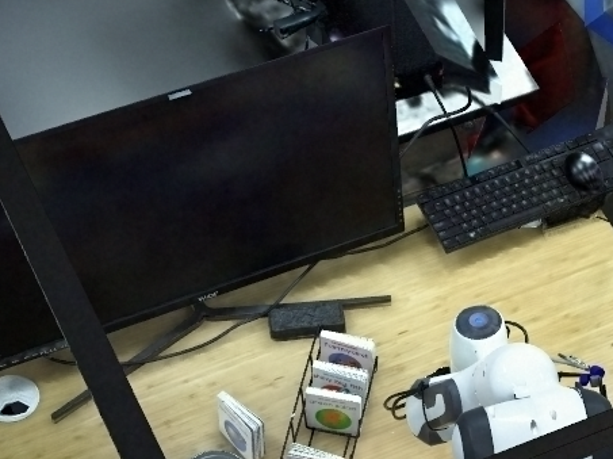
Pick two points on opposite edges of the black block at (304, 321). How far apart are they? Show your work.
Actual size: about 12.8 cm
Endpoints: (268, 326), (344, 317)
Size in pixels = sqrt((344 - 268)^2 + (326 - 317)^2) = 77 px
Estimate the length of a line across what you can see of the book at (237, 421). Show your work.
Actual size: about 11.3 cm
Endpoints: (217, 400), (265, 451)
Size in pixels = sqrt((265 - 217)^2 + (451 - 400)^2) = 70 px
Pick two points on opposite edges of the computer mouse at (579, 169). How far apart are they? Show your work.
Actual size: about 8.5 cm
Endpoints: (567, 156), (600, 190)
Size in pixels = sqrt((600 - 567)^2 + (190 - 156)^2) = 47 px
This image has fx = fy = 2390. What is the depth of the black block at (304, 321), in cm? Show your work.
Distance from the camera = focal length * actual size / size in pixels = 2390 * 12.8 / 77 = 397.3 cm
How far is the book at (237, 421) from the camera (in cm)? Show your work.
Distance from the camera = focal length * actual size / size in pixels = 2390 * 11.3 / 70 = 385.8 cm
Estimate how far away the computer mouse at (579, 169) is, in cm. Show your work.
Distance from the camera = focal length * actual size / size in pixels = 2390 * 8.5 / 47 = 432.2 cm
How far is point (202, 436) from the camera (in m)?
3.85
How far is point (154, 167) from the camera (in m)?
3.72
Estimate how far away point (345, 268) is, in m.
4.08
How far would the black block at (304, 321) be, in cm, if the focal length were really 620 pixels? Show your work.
Distance from the camera = focal length * actual size / size in pixels = 620 * 12.8 / 77 = 103.1 cm
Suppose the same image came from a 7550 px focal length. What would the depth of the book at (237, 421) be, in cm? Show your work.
Distance from the camera = focal length * actual size / size in pixels = 7550 * 11.3 / 70 = 1218.8 cm
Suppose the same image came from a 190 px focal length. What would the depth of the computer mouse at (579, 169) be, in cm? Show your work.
Distance from the camera = focal length * actual size / size in pixels = 190 * 8.5 / 47 = 34.4 cm
